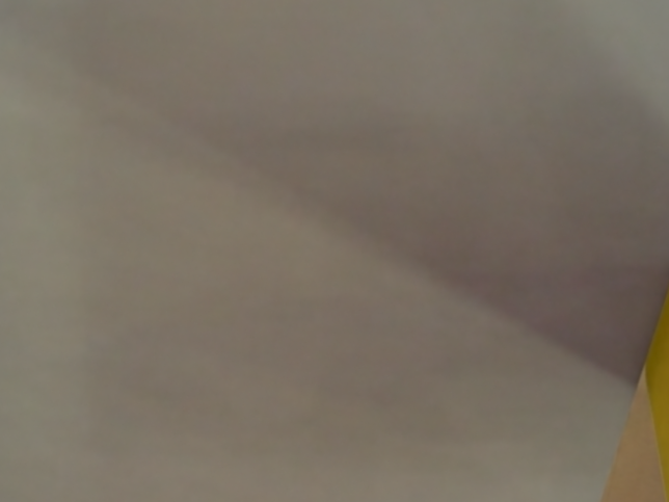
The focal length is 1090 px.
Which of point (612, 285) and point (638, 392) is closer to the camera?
point (612, 285)

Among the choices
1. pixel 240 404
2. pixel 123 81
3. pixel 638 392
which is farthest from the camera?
pixel 638 392

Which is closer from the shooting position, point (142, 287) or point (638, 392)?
point (142, 287)

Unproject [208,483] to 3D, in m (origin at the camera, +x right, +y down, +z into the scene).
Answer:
(-0.013, 0.023, 0.107)

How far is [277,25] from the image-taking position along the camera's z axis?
73mm

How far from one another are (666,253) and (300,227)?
0.096 ft

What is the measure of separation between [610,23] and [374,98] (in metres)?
0.017

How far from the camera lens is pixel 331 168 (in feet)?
0.267

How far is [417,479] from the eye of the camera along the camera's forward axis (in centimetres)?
10.7

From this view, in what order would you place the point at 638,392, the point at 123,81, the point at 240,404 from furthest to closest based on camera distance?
the point at 638,392
the point at 240,404
the point at 123,81

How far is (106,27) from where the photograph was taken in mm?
73

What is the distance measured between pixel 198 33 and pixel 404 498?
0.056 metres

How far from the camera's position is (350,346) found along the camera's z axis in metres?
0.094

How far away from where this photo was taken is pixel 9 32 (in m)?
0.073

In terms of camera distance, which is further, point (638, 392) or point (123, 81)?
point (638, 392)

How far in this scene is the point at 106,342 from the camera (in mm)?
93

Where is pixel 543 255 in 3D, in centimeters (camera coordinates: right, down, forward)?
(1.7, 0.0, 8.8)

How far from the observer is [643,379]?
174mm

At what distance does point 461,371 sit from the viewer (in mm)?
97

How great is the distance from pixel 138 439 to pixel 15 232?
27mm

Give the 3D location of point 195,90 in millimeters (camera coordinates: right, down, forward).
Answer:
(-10, -11, 76)

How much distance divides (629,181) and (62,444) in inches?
2.25

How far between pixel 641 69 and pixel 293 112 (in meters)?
0.024
